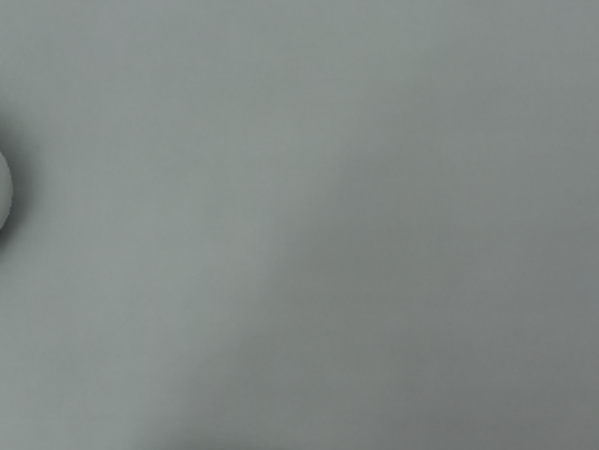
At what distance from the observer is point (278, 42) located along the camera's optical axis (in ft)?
0.44

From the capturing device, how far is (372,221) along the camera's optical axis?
13.2 centimetres

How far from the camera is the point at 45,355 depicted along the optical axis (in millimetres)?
127

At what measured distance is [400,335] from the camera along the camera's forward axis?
13.1 cm

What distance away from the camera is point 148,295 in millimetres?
129

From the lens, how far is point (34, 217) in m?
0.13

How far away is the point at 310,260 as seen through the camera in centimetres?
13.1

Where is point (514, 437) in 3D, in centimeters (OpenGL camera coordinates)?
(2.0, -2.0, -13.0)

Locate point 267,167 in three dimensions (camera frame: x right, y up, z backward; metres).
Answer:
(-0.003, 0.006, -0.132)

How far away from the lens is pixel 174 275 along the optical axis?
130mm

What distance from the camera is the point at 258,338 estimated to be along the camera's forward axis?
0.13 metres
